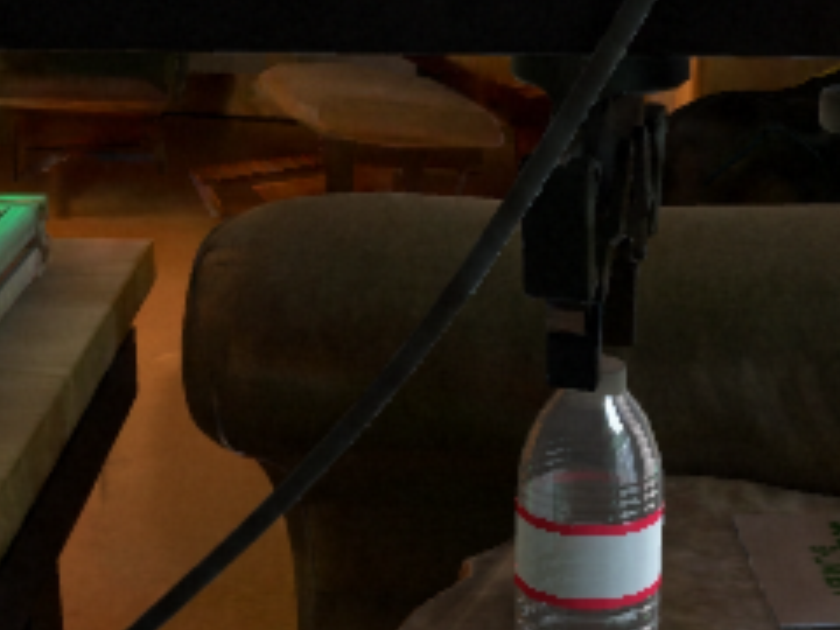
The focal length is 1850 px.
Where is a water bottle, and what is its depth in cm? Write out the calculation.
Position in the image: (610, 582)
Endpoints: (514, 596), (658, 596)
Size in the image = 658 - 514 = 144 px
True size ≈ 6.3 cm
Depth = focal length * true size / size in the image = 1850 * 6.3 / 144 = 80.9 cm
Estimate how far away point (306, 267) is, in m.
1.278
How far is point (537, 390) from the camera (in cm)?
122.9
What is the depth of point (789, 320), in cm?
119.4
